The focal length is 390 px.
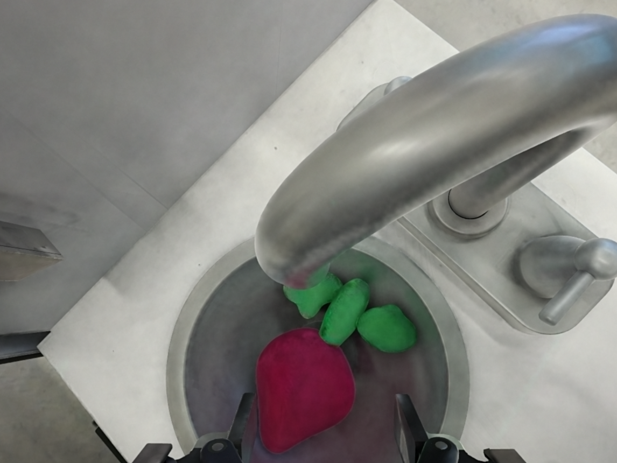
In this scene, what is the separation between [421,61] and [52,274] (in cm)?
23.4

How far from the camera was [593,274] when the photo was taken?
5.75 inches

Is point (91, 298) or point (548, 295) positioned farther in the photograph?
point (91, 298)

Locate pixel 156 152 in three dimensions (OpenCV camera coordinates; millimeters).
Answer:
(-74, -38, 195)

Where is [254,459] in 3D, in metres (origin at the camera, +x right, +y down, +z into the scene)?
(-0.032, 0.136, 0.232)

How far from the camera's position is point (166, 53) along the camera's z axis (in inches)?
6.13

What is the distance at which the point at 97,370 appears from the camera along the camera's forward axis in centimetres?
23.1

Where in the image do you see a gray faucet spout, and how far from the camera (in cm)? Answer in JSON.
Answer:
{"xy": [389, 151], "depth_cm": 6.0}

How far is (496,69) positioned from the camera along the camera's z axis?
0.189ft

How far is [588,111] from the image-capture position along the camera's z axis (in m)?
0.064

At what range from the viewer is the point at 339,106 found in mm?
237

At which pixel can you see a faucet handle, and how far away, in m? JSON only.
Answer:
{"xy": [561, 274], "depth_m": 0.163}

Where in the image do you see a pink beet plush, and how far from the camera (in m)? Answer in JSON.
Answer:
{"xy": [290, 399], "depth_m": 0.217}

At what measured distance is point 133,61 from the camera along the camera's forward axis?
0.147 m

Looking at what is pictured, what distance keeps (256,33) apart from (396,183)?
0.155 m

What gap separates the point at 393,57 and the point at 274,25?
8.1 cm

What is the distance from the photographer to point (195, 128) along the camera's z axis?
20.4cm

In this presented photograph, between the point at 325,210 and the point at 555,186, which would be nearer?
the point at 325,210

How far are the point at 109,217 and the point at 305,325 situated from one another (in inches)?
5.71
